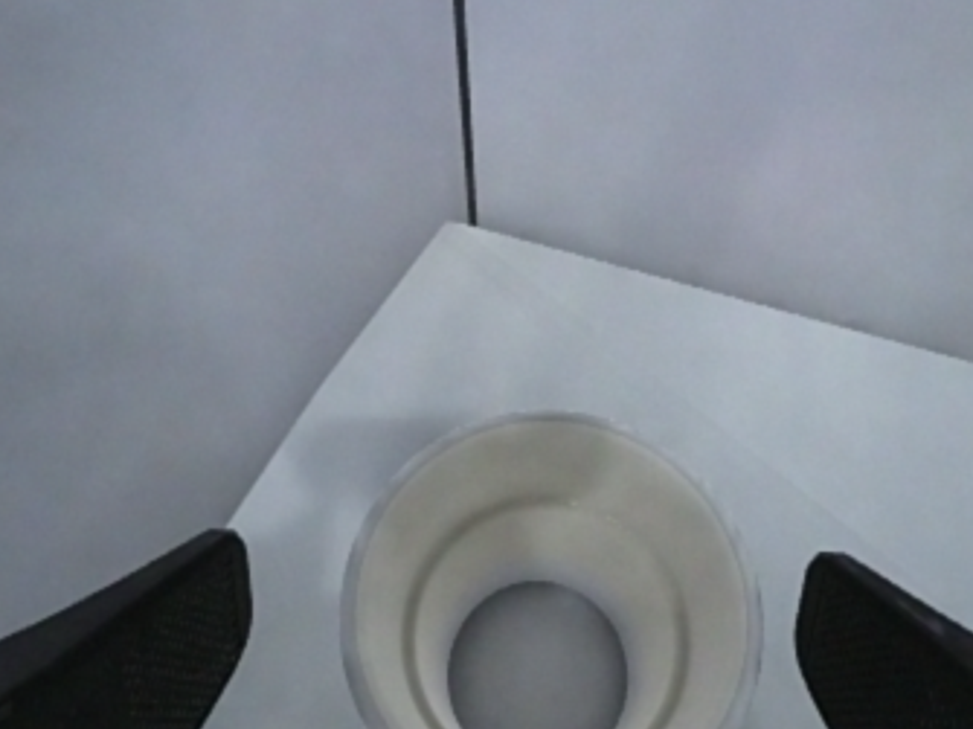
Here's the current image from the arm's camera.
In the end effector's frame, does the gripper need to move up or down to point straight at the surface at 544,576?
down
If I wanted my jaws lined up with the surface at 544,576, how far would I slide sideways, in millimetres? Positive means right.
5
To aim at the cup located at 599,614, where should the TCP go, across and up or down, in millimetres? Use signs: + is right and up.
(20, -47)
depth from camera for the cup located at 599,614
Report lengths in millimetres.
181
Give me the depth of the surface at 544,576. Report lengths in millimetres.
183
